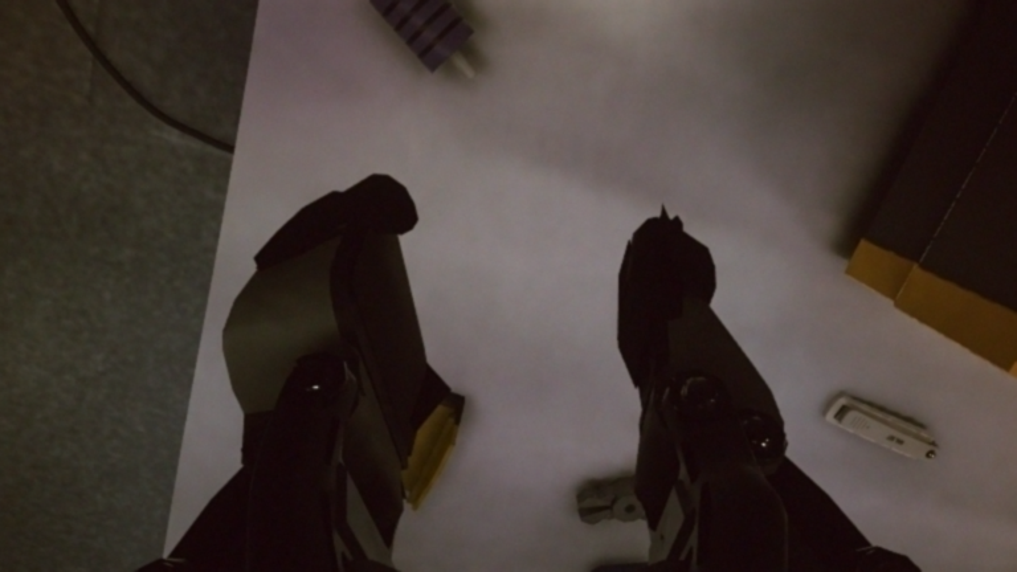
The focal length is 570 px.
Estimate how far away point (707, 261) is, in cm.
10.7
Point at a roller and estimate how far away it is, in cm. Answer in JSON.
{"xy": [421, 21], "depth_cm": 20.1}
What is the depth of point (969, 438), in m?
0.328
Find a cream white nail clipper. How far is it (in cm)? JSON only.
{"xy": [842, 415], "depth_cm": 30.2}
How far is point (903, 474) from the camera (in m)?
0.334
